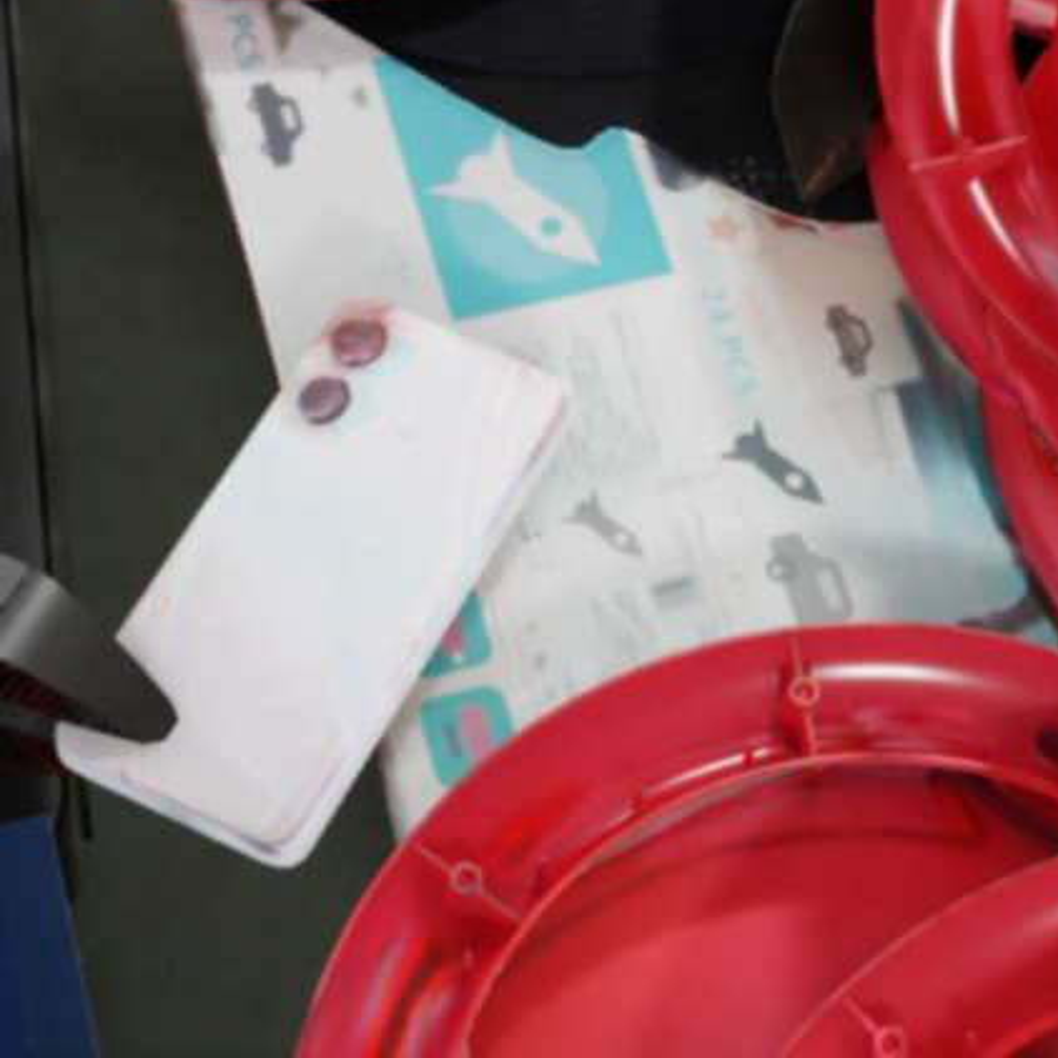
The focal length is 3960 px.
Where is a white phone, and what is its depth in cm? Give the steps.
Location: (287, 678)
Edges: (203, 505), (436, 648)
Size in the image = sqrt((436 - 203)**2 + (648 - 505)**2) = 273 px
True size ~ 7.7 cm
Distance from the camera = focal length * true size / size in the image = 3960 * 7.7 / 273 = 111.7 cm
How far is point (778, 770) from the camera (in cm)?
106.0
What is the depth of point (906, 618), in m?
1.13
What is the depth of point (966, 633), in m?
1.09
